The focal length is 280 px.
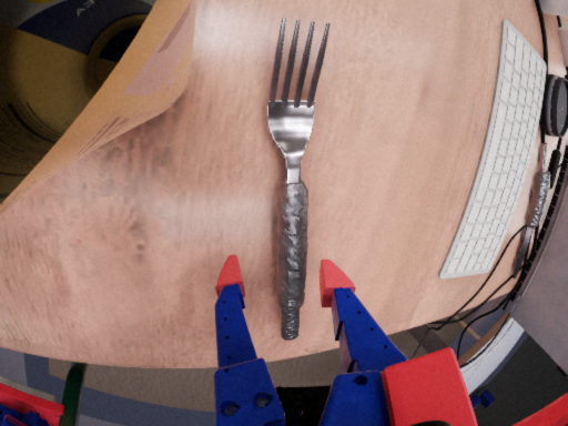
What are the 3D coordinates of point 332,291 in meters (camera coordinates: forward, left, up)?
(0.124, -0.022, -0.036)

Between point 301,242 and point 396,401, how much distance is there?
0.109m

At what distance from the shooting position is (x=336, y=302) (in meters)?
0.116

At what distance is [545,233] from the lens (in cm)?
33.8

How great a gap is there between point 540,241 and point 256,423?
0.542m

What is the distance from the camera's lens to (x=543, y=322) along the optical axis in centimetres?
31.1

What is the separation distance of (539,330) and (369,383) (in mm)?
510

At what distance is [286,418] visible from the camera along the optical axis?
0.230ft

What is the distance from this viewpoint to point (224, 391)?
7.1 centimetres

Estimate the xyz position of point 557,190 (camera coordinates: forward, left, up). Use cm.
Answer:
(31.5, -46.7, 3.9)

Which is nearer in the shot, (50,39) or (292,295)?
(50,39)

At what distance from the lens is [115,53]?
3.79 inches

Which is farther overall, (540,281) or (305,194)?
(540,281)

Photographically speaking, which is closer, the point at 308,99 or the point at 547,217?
the point at 308,99

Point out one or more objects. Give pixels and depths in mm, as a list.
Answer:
- white keyboard (503, 163): 222 mm
- fork (285, 112): 142 mm

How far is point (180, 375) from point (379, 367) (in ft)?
4.795

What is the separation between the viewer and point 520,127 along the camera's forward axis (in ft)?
0.693

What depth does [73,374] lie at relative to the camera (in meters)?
0.197
